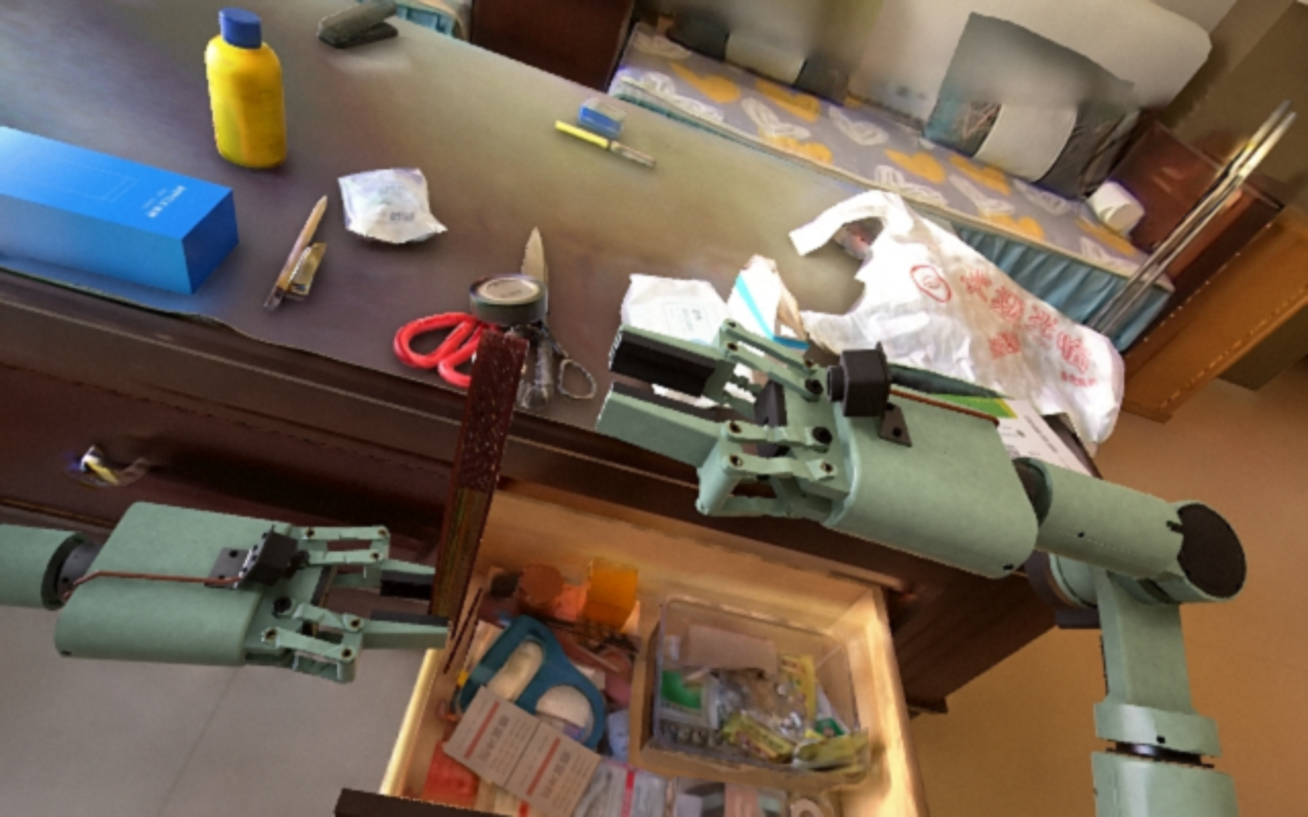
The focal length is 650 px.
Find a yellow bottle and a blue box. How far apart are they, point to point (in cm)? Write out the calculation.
Yellow bottle: pixel (252, 92), depth ~ 57.2 cm
Blue box: pixel (170, 246), depth ~ 46.0 cm
Difference across the image ~ 16.2 cm
Depth difference = 57.2 - 46.0 = 11.2 cm
Distance = sqrt(difference across the image**2 + depth difference**2) = sqrt(16.2**2 + 11.2**2) = 19.7 cm
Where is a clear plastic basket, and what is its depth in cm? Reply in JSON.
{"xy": [812, 783], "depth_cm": 65.3}
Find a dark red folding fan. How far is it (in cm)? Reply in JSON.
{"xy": [501, 395], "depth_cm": 31.3}
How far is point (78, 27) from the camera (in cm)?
69.5
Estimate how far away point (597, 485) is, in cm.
59.5
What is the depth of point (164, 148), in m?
0.600
